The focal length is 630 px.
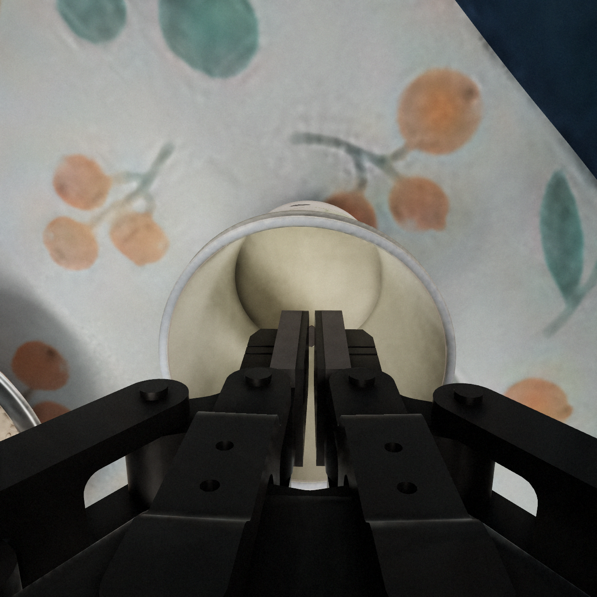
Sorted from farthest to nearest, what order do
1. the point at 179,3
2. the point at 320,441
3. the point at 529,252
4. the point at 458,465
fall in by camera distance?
the point at 529,252 > the point at 179,3 > the point at 320,441 > the point at 458,465

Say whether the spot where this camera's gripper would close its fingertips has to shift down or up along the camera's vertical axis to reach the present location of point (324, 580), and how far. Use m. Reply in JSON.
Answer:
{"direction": "down", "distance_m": 0.017}

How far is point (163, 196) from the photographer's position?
0.23 metres

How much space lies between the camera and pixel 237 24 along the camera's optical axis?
0.21m

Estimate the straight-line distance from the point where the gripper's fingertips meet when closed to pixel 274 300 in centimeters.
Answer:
7.5

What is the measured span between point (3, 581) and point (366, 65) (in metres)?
0.19

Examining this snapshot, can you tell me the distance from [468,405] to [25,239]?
0.613 ft

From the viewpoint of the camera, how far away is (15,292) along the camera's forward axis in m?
0.24

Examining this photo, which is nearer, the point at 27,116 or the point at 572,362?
the point at 27,116

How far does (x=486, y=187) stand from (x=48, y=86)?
157 mm

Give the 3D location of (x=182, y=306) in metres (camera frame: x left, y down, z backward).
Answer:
(0.029, 0.002, -0.157)

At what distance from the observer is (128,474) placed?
112mm

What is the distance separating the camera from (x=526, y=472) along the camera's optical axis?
3.70 inches

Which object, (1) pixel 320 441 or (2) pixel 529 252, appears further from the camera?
(2) pixel 529 252

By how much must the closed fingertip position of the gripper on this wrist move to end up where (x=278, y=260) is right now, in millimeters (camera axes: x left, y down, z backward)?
(10, -28, -68)

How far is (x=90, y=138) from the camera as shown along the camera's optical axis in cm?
22.2

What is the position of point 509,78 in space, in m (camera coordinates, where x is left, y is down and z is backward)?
(-0.071, -0.074, -0.213)

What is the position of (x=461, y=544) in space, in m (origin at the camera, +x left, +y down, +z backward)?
(-0.016, 0.025, -0.064)

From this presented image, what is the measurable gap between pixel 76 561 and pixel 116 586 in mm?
18

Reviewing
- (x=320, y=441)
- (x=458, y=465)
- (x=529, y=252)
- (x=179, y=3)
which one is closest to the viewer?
(x=458, y=465)

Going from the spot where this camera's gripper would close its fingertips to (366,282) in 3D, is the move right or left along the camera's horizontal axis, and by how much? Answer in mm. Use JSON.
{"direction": "right", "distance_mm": 21}

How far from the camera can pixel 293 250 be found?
0.726 ft

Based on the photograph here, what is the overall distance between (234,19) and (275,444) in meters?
0.16

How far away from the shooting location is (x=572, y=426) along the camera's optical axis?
9.99 inches

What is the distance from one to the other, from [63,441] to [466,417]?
0.06 m

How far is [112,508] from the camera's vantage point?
111 mm

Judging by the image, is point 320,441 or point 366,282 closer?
point 320,441
